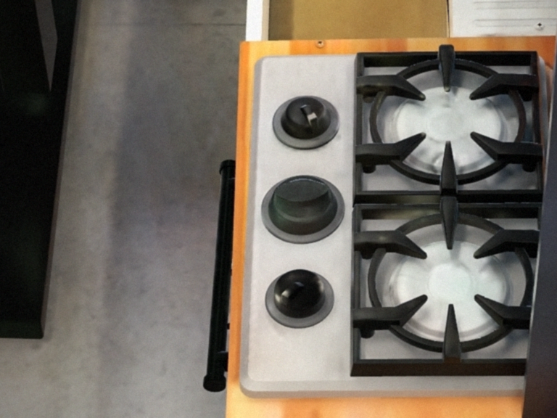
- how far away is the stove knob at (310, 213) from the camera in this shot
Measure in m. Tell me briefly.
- The depth of the stove knob at (310, 213) is 1.71 m.
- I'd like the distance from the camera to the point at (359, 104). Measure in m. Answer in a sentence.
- The picture puts the point at (359, 104) at a depth of 1.77 m.
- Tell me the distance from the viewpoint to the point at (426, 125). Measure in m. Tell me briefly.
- The point at (426, 125) is at a depth of 1.76 m.
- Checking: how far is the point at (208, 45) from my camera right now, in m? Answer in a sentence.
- Measured from the camera, the point at (208, 45) is 2.61 m away.
